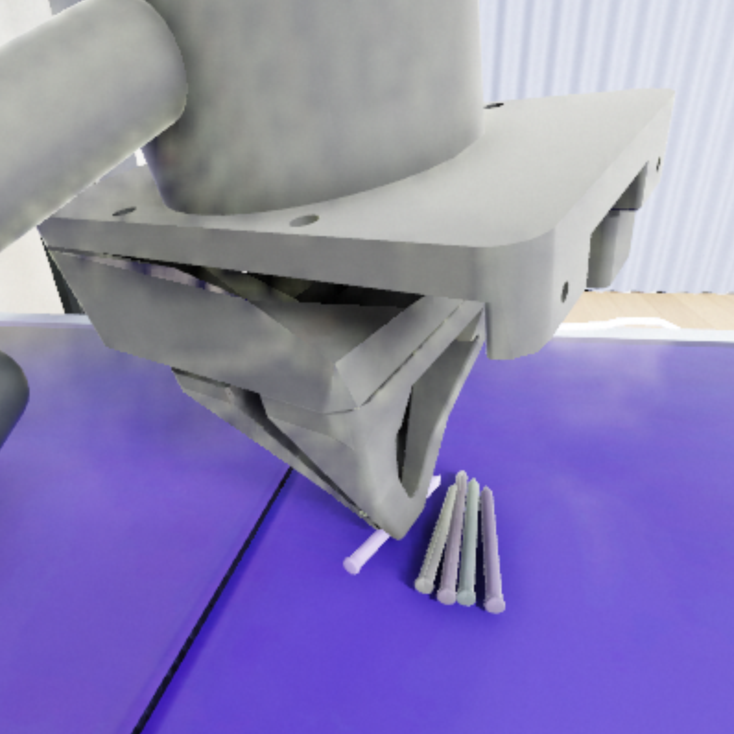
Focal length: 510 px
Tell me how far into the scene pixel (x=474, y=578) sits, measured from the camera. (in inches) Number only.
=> 5.1
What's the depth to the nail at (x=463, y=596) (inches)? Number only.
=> 4.7
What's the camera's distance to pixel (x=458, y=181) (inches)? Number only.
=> 2.7
